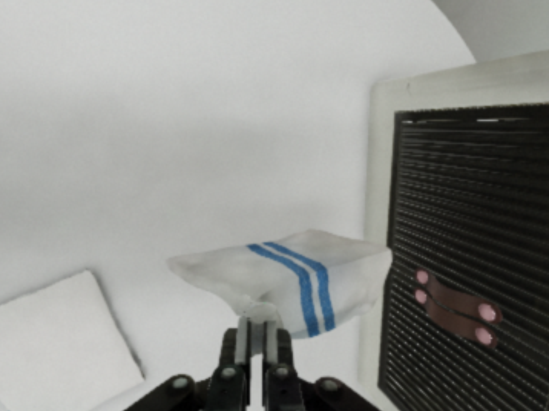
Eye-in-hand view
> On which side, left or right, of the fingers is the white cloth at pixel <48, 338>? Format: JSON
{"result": "left"}
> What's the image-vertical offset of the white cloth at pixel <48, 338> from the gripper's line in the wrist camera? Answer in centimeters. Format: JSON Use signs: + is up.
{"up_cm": -11.2}
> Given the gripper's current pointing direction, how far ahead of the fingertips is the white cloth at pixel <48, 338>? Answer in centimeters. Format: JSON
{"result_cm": 16.3}
